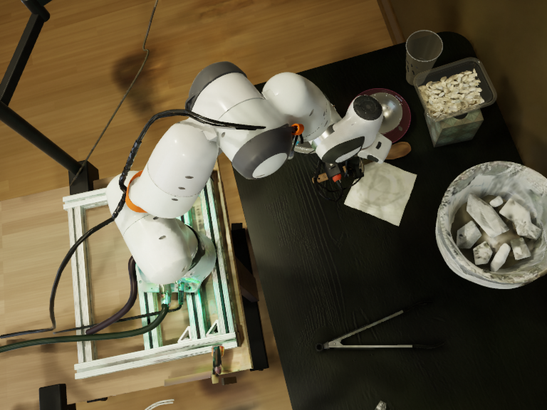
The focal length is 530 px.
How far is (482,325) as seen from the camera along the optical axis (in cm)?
139.6

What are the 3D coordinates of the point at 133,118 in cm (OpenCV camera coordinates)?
(-65.0, -40.2, 248.4)

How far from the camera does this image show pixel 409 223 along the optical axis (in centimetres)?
149.4

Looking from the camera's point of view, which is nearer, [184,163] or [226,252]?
[184,163]

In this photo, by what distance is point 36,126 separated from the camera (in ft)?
8.30

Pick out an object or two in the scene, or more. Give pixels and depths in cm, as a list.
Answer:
- long whitish chunk [476,213]: 127.2 cm
- pale angular chunk [471,235]: 125.5 cm
- white napkin [387,186]: 153.0 cm
- small whitish chunk [506,248]: 123.3 cm
- clear plastic cup [431,49]: 151.8 cm

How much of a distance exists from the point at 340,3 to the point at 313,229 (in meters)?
1.46

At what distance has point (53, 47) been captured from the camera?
2649 mm

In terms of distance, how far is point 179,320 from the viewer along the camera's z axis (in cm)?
143.3

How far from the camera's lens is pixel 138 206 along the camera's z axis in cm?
100.2

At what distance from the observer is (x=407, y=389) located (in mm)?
1371

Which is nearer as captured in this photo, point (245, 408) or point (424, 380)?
point (424, 380)

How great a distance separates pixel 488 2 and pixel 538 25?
0.842ft

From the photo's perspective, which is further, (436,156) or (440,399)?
(436,156)

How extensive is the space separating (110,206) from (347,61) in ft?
3.01

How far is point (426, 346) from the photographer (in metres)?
1.37

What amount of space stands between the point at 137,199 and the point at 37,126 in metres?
1.80

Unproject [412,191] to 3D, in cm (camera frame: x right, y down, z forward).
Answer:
(39.6, -3.9, 152.0)
